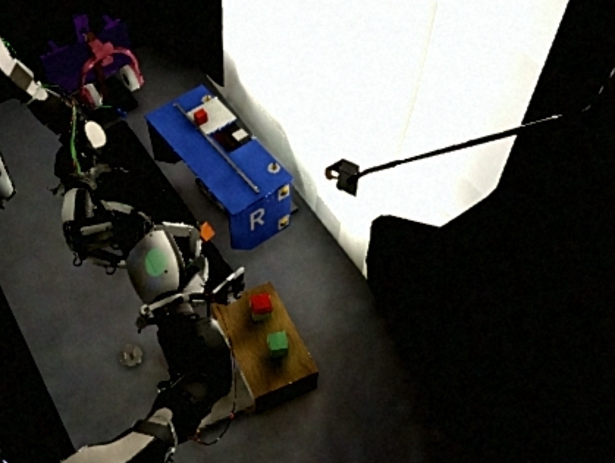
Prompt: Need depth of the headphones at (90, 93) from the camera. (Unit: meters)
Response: The headphones at (90, 93) sits about 1.55 m away.

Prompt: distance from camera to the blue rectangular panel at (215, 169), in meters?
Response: Approximately 1.35 m.

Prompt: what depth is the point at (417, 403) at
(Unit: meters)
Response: Approximately 1.34 m.

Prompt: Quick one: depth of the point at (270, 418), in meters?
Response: Approximately 1.31 m.

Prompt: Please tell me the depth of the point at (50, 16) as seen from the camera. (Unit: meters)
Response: Its depth is about 1.90 m.

